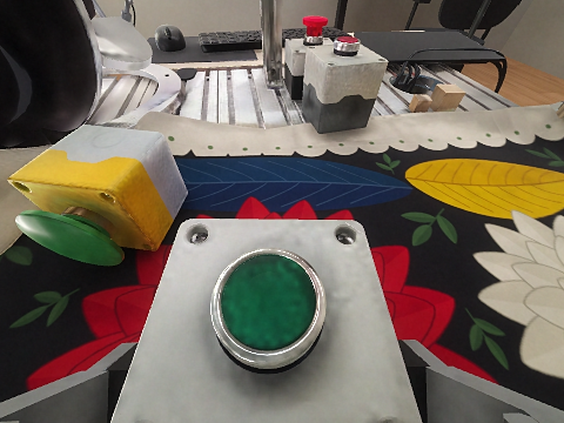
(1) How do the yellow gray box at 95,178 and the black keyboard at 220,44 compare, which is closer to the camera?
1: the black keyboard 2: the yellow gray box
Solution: 2
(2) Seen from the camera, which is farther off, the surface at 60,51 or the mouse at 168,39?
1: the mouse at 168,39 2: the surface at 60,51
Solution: 1
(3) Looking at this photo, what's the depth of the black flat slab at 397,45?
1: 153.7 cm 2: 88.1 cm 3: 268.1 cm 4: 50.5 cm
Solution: 4
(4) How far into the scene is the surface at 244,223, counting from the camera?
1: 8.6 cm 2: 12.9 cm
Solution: 1
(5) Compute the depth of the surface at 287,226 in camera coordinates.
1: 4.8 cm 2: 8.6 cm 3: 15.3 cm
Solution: 2
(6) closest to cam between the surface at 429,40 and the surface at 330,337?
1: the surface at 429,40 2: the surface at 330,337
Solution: 2
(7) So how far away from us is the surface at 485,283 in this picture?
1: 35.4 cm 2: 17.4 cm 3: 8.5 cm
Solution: 2
